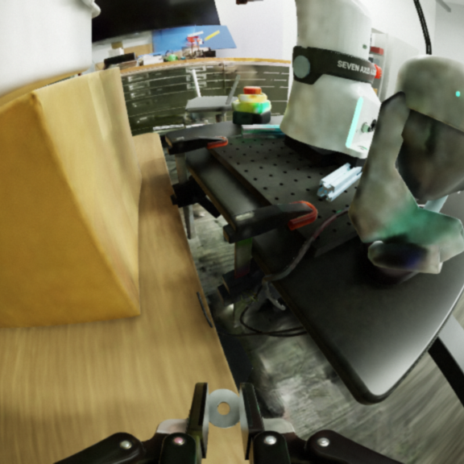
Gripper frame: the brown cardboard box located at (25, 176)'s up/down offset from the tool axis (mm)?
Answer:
Up 126 millimetres
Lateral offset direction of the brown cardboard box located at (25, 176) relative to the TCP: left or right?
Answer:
Left
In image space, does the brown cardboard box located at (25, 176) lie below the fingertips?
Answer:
No
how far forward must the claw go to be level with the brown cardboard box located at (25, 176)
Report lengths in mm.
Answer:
Roughly 18 millimetres
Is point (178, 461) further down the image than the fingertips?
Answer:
Yes
